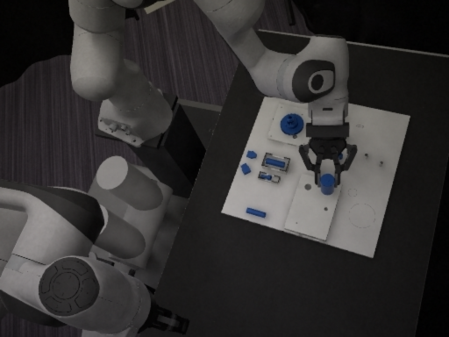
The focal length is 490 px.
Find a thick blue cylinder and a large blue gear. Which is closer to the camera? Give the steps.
Thick blue cylinder: at (327, 182), depth ≈ 112.8 cm
Large blue gear: at (290, 130), depth ≈ 127.8 cm
Compare the depths: 112.8 < 127.8
Closer: thick blue cylinder
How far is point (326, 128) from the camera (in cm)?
103.0
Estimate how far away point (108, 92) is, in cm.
105.1
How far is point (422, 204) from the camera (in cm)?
116.1
